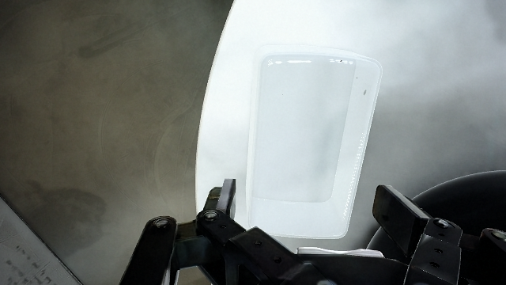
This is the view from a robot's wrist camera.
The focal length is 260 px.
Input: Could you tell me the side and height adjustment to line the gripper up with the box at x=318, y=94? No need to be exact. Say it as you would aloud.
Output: Right: one centimetre; up: six centimetres
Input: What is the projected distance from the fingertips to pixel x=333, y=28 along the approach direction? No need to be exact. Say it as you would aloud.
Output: Seven centimetres
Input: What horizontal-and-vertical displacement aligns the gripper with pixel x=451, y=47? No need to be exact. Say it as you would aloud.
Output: Right: thirteen centimetres; up: nine centimetres
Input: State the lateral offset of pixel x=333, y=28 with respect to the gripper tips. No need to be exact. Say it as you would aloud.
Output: Right: three centimetres
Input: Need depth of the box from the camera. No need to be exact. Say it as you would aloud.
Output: Sixteen centimetres
